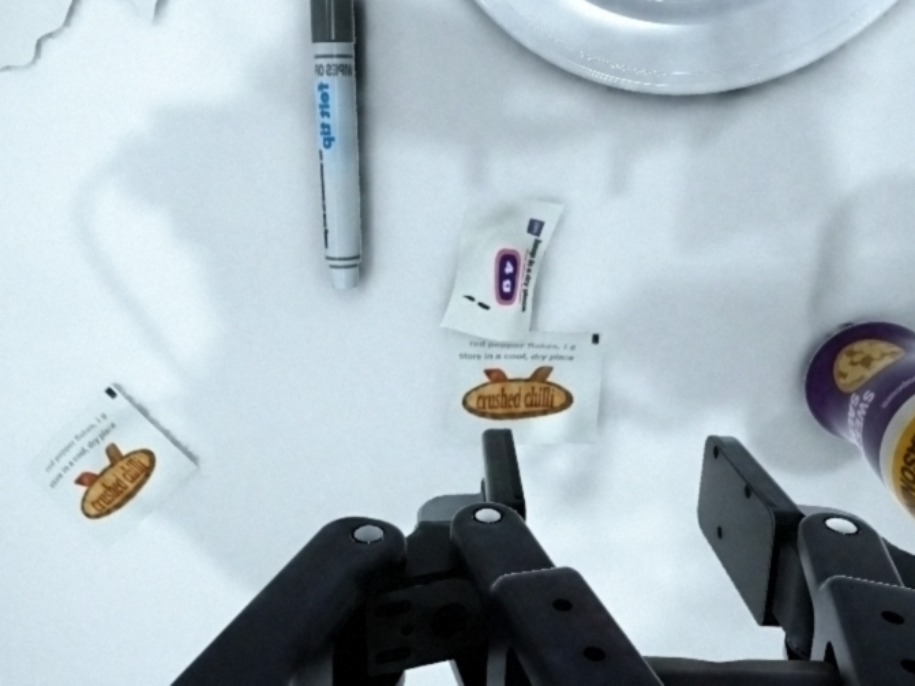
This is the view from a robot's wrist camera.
you need to point at the curved white packet - up or down in your camera picture?
The answer is up.

To center the gripper on the bottle @ (862,404), go left or right?
Right for the bottle @ (862,404).

Horizontal alignment with the curved white packet requires moving which way, left or right?
My answer: left.

Distance between end-effector fingertips and point (829,381), in inches?
That's about 5.8 in.

teleop check: sideways distance from claw to point (244,194), in inches?
About 4.5 in left.

